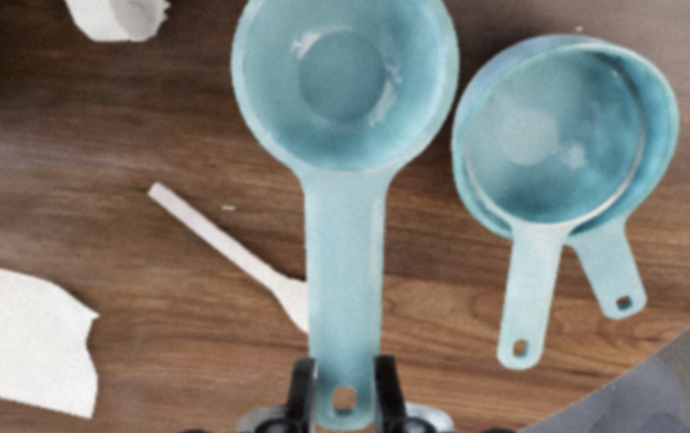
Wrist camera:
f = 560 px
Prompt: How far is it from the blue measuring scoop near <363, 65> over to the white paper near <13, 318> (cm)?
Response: 30.6 cm

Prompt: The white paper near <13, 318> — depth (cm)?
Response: 36.2 cm

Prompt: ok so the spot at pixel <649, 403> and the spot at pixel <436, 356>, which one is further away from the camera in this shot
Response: The spot at pixel <649, 403>

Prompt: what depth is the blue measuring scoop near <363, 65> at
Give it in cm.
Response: 18.5 cm

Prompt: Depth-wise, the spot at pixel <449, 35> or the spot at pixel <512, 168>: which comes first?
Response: The spot at pixel <449, 35>

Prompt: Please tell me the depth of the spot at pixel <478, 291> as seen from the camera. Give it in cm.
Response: 35.2 cm

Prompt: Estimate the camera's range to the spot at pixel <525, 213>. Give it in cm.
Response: 27.3 cm

